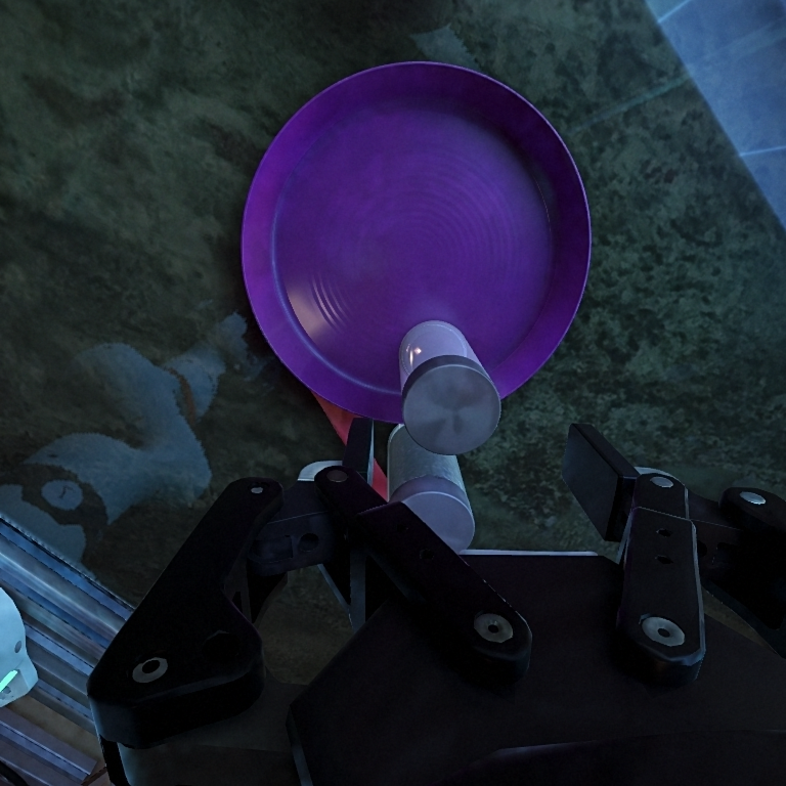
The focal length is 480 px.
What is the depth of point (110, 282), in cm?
27.9
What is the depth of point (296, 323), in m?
0.284
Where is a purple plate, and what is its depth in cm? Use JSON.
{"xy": [429, 190], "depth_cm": 26.0}
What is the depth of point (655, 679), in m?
0.068
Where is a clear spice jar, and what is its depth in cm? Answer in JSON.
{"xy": [432, 332], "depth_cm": 25.6}
